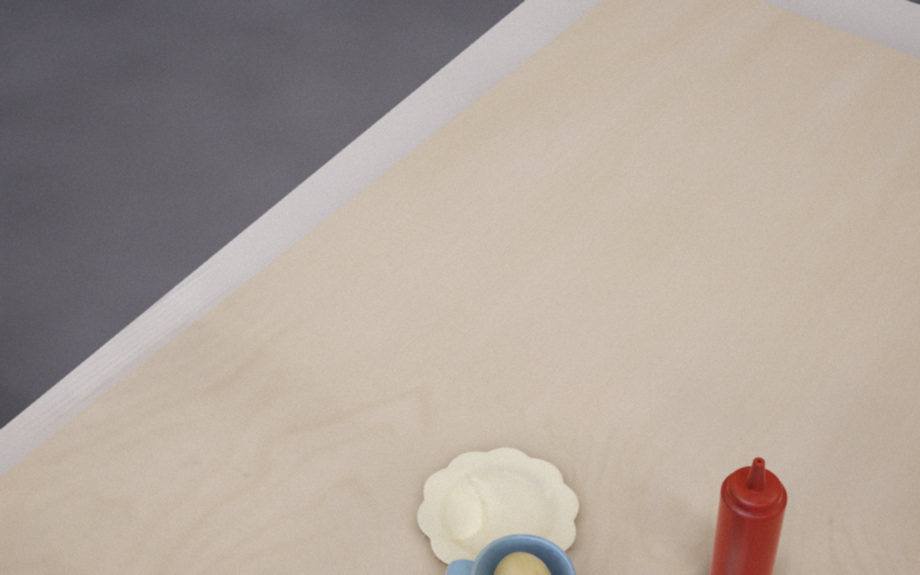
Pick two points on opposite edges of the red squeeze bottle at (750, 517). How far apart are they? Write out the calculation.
Actual size ≈ 3.4 cm
Edges: (717, 513), (783, 522)
Size in pixels = √((783 - 717)² + (522 - 513)²) = 67 px
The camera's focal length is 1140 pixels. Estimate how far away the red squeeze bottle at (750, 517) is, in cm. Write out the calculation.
Distance = focal length · actual size / size in pixels = 1140 · 3.4 / 67 = 57.9 cm
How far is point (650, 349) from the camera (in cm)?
80.1
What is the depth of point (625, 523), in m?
0.690
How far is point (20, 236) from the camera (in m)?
2.053
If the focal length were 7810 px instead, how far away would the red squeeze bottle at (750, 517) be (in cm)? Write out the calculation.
Distance = focal length · actual size / size in pixels = 7810 · 3.4 / 67 = 396.3 cm
